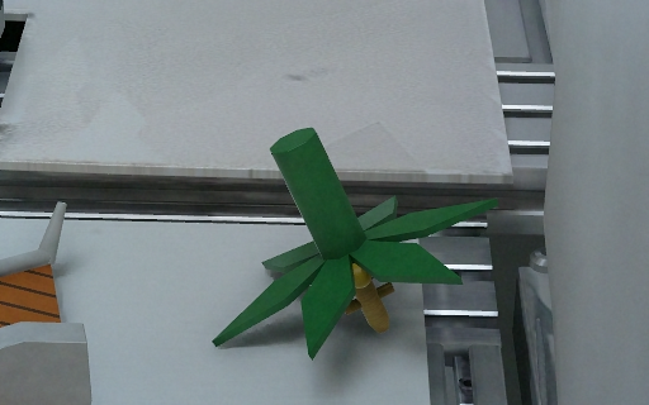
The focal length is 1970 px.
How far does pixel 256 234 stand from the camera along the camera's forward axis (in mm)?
676

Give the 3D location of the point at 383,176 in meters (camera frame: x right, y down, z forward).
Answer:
(0.021, -0.009, 0.702)

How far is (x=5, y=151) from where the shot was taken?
711mm

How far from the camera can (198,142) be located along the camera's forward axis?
71.9cm

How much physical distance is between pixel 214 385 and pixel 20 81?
210 mm

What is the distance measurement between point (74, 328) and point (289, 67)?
253 mm

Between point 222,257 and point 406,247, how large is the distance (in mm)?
87

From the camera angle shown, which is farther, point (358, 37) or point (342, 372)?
point (358, 37)

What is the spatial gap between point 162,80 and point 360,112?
80mm

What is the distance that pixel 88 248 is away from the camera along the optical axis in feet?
2.183

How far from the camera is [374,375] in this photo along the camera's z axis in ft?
1.979

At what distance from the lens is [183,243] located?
66.9cm

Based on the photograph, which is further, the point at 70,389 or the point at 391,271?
the point at 391,271

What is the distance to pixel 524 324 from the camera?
0.684 meters

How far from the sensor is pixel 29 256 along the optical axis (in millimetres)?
634

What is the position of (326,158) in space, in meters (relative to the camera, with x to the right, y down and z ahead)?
(0.001, -0.013, 0.599)

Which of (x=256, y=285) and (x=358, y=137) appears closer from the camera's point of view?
(x=256, y=285)

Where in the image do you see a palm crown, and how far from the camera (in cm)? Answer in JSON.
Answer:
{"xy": [320, 267], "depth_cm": 60.8}
